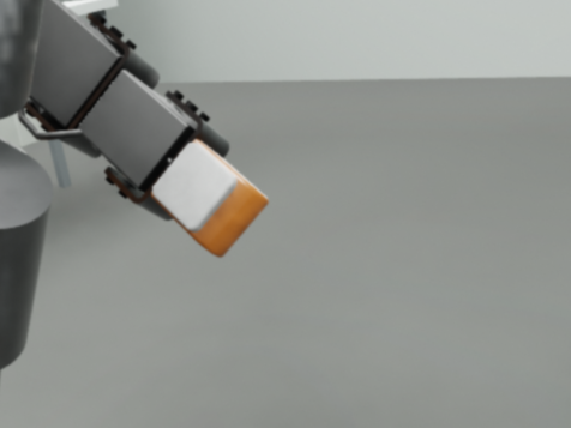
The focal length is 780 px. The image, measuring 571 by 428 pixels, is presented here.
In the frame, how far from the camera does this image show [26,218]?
8.8cm

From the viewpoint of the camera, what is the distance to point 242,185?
24.8 cm

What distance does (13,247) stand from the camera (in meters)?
0.089

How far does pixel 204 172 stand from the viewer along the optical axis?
25.1 centimetres

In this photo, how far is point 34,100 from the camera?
283 mm

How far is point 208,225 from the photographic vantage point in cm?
24.8

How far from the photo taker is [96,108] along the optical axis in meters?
0.277

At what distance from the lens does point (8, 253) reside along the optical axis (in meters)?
0.089

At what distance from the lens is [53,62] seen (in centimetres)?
28.3
